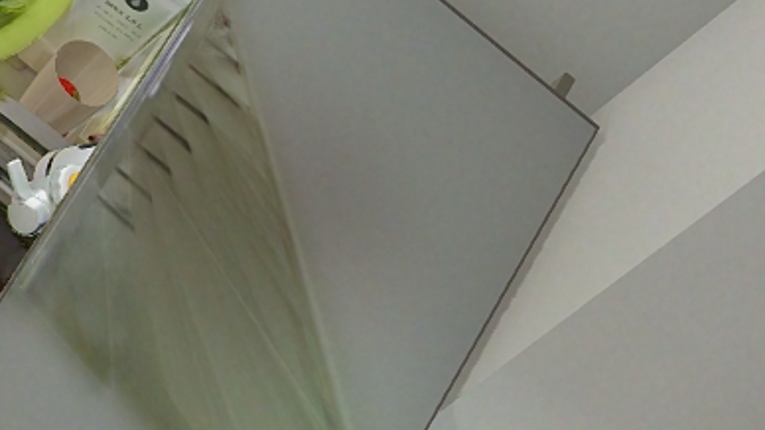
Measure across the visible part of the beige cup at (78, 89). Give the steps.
Real size ≈ 5.7 cm
Opposite edges: (45, 63), (101, 108)
Size in pixels = sqrt((101 - 45)^2 + (108 - 63)^2) = 72 px
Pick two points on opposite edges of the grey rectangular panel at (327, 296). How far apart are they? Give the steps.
Real size ≈ 30.6 cm
Opposite edges: (96, 146), (455, 380)
Size in pixels = sqrt((455 - 96)^2 + (380 - 146)^2) = 429 px
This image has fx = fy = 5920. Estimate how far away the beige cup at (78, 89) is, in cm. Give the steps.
Depth = focal length * real size / size in pixels = 5920 * 5.7 / 72 = 468.7 cm
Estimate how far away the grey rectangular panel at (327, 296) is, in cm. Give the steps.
Depth = focal length * real size / size in pixels = 5920 * 30.6 / 429 = 422.3 cm
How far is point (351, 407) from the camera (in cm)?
409.7
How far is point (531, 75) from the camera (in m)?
4.313
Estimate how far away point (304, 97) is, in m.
4.200
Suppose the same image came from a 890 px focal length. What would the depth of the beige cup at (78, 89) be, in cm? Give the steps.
Depth = focal length * real size / size in pixels = 890 * 5.7 / 72 = 70.5 cm
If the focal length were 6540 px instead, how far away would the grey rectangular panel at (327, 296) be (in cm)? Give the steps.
Depth = focal length * real size / size in pixels = 6540 * 30.6 / 429 = 466.5 cm
